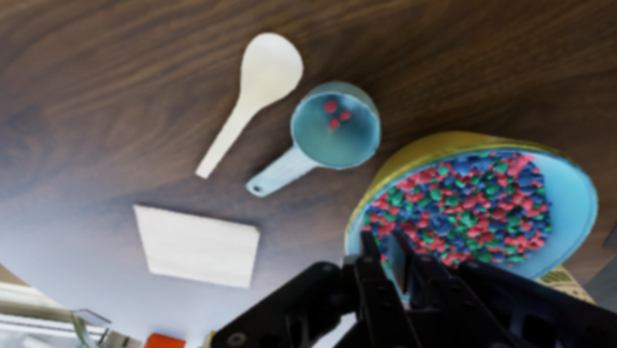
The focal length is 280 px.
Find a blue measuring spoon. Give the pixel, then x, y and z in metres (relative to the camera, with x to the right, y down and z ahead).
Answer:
(365,139), at (0.044, -0.025, 0.210)

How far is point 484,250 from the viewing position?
0.230m

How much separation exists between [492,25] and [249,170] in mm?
210

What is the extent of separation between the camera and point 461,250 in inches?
9.26

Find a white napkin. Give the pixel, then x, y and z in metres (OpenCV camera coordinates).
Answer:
(223, 258), at (-0.100, 0.104, 0.339)

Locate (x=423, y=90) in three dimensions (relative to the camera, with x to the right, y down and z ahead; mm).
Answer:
(85, -60, 202)

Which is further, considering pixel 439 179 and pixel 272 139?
pixel 272 139

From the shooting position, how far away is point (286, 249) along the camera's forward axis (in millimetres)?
327

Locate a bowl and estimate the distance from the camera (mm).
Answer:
(580, 208), 171 mm

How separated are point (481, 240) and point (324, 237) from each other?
158 millimetres

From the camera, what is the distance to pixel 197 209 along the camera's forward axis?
11.62 inches

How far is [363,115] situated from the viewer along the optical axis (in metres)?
0.208

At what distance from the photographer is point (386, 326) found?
0.072m

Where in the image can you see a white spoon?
(271, 81)

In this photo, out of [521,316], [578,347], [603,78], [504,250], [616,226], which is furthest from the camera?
[616,226]

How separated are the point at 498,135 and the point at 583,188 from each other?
0.073 m

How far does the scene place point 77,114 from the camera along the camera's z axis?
0.782ft

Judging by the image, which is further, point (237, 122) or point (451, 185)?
point (237, 122)

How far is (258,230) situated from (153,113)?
14.4cm

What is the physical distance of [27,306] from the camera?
2.845ft

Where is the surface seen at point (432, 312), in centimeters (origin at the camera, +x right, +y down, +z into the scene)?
(4.2, 4.7, 8.5)
